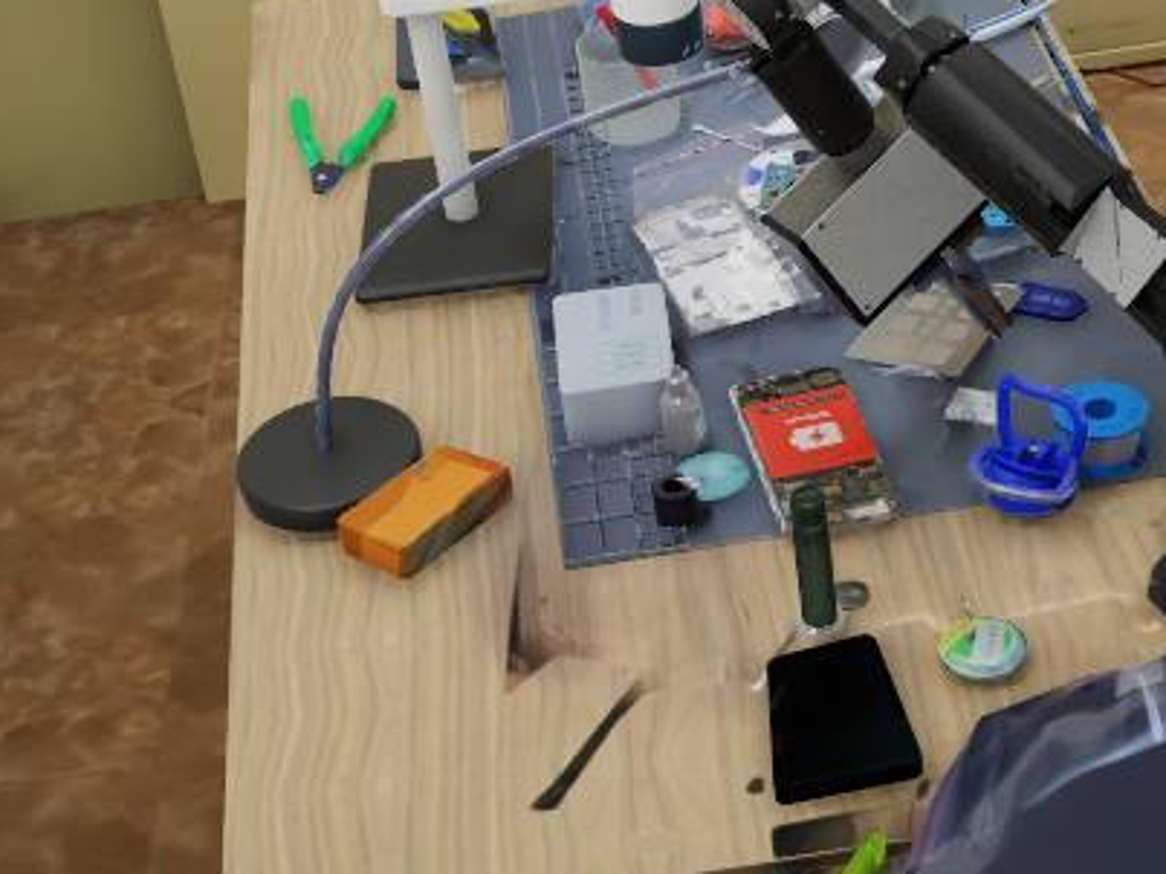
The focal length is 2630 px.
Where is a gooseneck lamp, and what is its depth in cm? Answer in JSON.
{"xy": [305, 487], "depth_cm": 163.6}
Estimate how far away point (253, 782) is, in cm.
145.1
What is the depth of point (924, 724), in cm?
141.2
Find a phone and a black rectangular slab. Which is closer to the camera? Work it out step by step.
Phone: at (788, 450), depth ≈ 161.5 cm
Black rectangular slab: at (852, 684), depth ≈ 142.9 cm
Compare the depths: 142.9 < 161.5
Closer: black rectangular slab
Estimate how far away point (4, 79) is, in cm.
335.0
